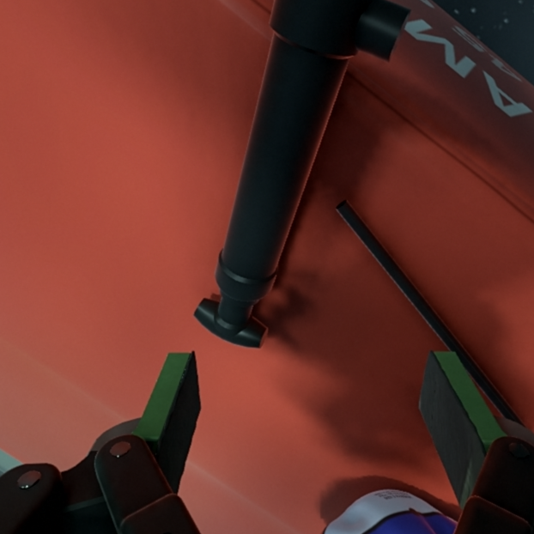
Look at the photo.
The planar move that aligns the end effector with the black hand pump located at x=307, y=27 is 0.1 cm to the left and 11.3 cm up.
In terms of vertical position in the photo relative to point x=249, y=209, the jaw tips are further down.
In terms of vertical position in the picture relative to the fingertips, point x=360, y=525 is further down.
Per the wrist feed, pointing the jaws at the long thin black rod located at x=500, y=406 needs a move down.
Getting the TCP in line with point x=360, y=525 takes 4.3 cm to the right and 20.3 cm down.
